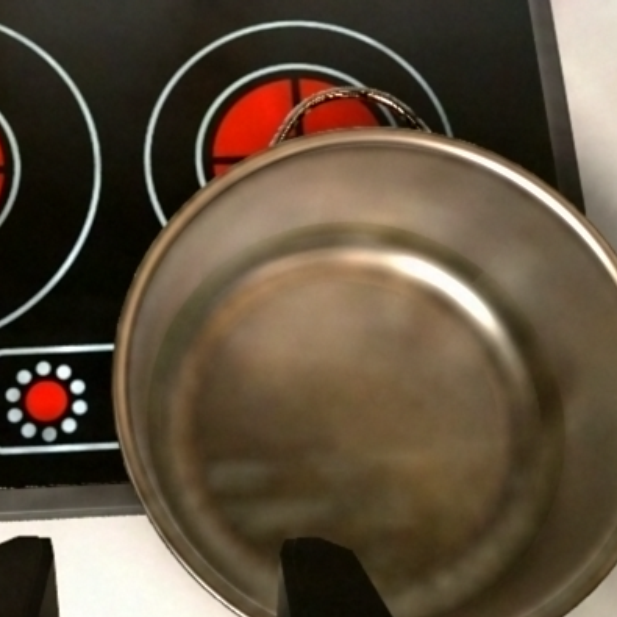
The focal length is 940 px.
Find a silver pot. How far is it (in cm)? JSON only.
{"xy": [453, 288], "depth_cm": 26.0}
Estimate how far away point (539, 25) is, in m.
0.29
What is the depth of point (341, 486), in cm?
24.8
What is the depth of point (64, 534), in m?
0.25
